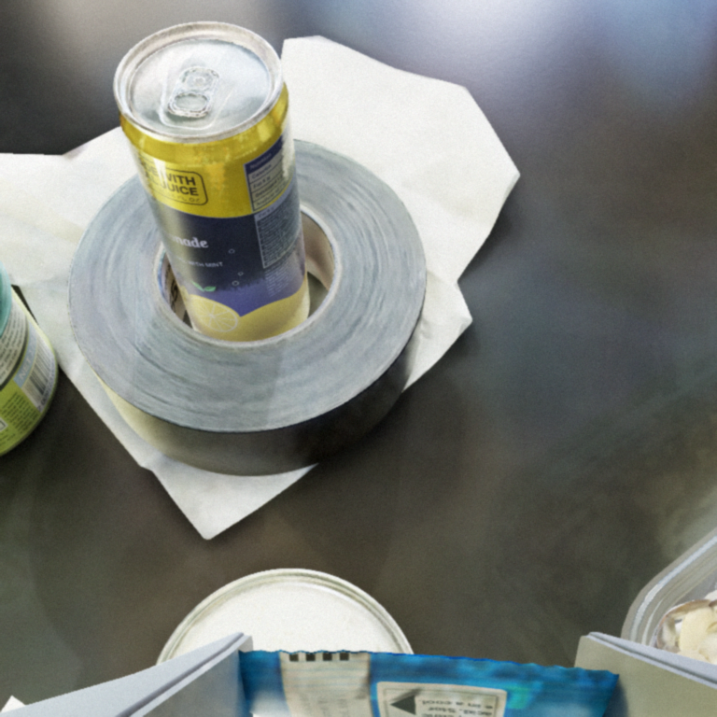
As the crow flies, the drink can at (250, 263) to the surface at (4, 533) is 0.156 m.
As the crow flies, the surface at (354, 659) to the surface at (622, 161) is 0.387 m.
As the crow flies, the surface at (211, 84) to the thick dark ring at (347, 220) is 0.107 m.
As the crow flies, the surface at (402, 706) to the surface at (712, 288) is 0.337 m.
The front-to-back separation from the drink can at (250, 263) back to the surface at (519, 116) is 0.149 m.
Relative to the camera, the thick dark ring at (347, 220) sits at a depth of 0.347 m.
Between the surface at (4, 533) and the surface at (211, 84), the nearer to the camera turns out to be the surface at (211, 84).
